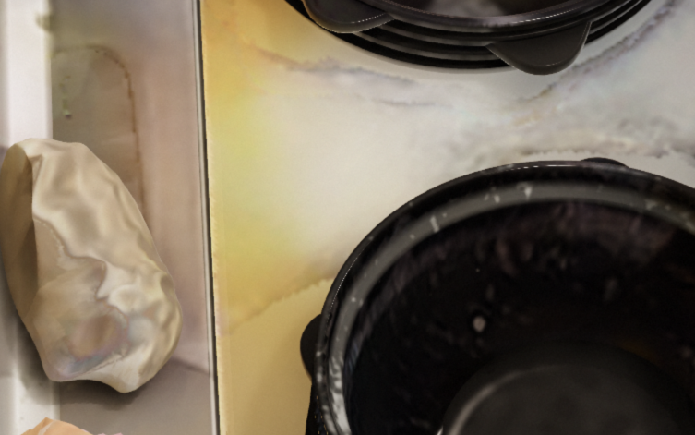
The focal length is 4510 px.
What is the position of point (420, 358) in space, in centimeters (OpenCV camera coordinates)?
(2.8, 5.3, 170.4)

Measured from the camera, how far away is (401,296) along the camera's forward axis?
1.69 metres

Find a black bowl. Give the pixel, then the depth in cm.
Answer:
(656, 303), 171.5 cm

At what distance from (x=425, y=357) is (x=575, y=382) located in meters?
0.06

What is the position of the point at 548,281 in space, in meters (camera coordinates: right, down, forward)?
(0.077, 0.024, 1.718)

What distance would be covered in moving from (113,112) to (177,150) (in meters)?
0.03

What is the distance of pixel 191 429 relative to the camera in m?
1.50

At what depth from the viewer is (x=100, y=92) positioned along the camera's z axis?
156.2 cm

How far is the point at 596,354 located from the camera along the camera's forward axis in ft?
5.65

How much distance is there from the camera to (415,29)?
1759mm

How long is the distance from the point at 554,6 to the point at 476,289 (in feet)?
0.42

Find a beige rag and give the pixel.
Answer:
[123,335]

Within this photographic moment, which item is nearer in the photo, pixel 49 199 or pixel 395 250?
pixel 49 199

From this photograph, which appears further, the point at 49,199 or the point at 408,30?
the point at 408,30

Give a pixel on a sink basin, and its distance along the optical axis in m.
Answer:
[204,191], 1.542 m

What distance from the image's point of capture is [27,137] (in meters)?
1.55

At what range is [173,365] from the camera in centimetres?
150.8

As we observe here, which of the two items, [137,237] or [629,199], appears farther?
[629,199]

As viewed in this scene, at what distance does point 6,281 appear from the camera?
1515 millimetres

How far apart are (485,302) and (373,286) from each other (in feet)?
0.22
